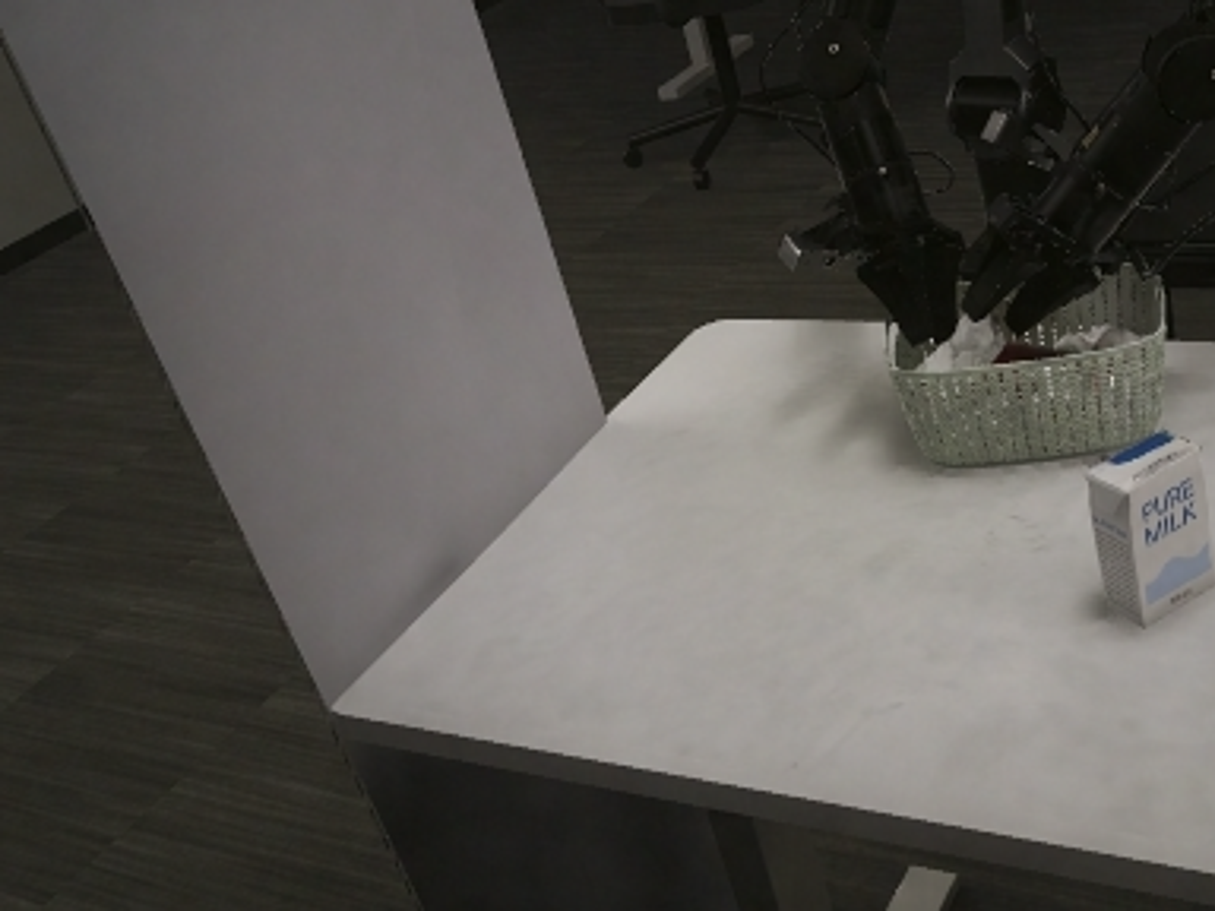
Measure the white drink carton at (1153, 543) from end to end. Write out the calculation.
Physical size ≈ 11.4 cm
Endpoints: (1141, 442), (1162, 616)
Size in pixels = √((1162 − 1141)² + (616 − 442)²) = 175 px
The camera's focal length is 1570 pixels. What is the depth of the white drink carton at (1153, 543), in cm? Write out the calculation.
Distance = focal length × physical size / size in pixels = 1570 × 11.4 / 175 = 102.3 cm
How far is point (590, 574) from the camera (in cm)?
120.7
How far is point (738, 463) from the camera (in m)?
1.30
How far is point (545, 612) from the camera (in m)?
1.17
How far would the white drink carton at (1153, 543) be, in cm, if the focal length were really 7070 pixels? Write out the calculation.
Distance = focal length × physical size / size in pixels = 7070 × 11.4 / 175 = 460.6 cm
